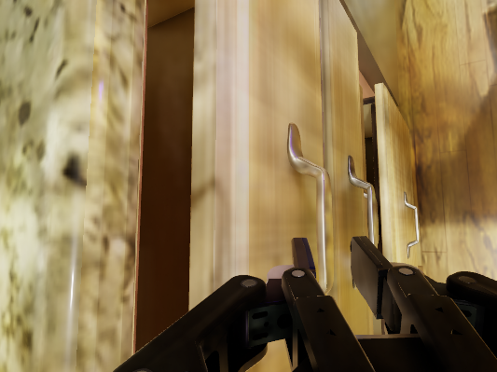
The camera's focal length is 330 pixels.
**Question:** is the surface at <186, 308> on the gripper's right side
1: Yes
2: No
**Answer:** 2

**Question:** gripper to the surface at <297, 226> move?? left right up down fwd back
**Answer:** 1.2 centimeters to the left, then 0.2 centimeters up, then 3.7 centimeters forward.

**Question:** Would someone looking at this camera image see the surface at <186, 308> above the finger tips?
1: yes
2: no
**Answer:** 2

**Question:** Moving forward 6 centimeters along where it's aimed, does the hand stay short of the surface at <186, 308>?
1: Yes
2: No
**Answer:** 1

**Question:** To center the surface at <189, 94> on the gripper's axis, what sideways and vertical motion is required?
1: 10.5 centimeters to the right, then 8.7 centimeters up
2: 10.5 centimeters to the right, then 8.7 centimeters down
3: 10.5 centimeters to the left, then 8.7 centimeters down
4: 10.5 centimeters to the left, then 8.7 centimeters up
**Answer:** 4

